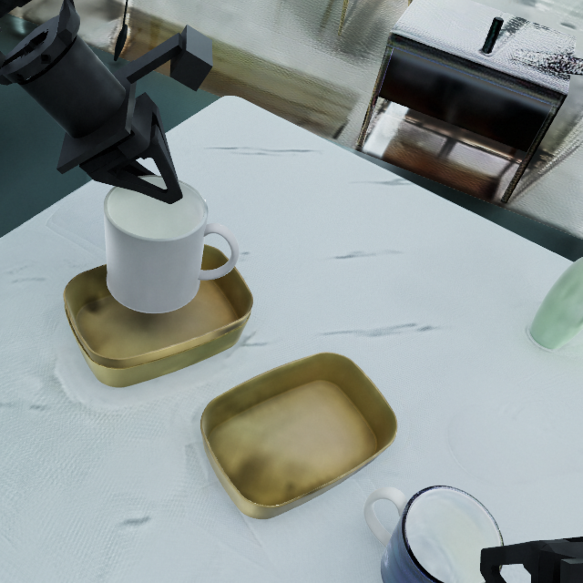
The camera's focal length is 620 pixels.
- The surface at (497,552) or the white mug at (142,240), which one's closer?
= surface at (497,552)
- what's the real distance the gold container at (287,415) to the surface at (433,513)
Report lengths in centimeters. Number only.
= 16.4
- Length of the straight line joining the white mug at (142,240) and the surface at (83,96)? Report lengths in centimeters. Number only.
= 11.4
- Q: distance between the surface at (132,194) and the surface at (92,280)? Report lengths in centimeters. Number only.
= 11.4
